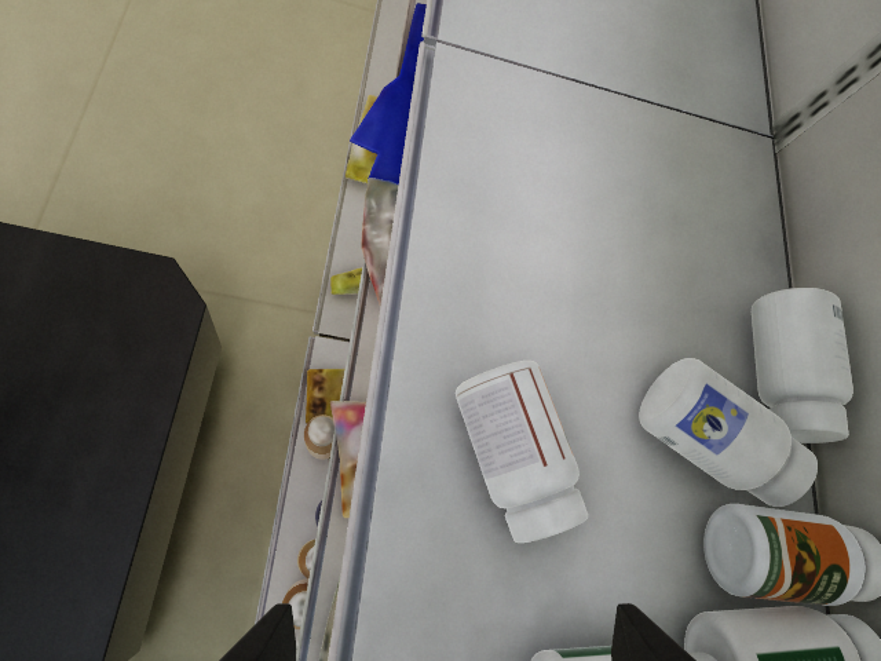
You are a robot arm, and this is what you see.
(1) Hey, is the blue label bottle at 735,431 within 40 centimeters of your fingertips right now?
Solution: Yep
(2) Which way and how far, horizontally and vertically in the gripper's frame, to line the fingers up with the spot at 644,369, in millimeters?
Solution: Aligning the claw with the spot at 644,369 in gripper coordinates takes 125 millimeters to the right and 53 millimeters down.
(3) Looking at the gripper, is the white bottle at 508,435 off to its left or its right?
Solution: For the white bottle at 508,435, it's right.
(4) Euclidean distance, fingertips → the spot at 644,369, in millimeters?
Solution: I estimate 280 millimeters.
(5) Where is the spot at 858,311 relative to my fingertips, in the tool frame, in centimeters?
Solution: Measured from the fingertips in the gripper's frame, the spot at 858,311 lies 25.5 centimeters to the right, 1.7 centimeters down and 25.3 centimeters forward.
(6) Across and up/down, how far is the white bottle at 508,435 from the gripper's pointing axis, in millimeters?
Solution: Move the gripper 30 millimeters to the right and 50 millimeters down.
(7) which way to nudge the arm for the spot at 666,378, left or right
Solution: The answer is right.
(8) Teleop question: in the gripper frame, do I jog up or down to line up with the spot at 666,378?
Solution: In the tool frame, the vertical direction toward the spot at 666,378 is down.
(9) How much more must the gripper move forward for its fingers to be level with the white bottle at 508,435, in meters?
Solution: It's 0.159 meters.
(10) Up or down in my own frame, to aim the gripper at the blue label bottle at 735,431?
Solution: In the tool frame, the vertical direction toward the blue label bottle at 735,431 is down.
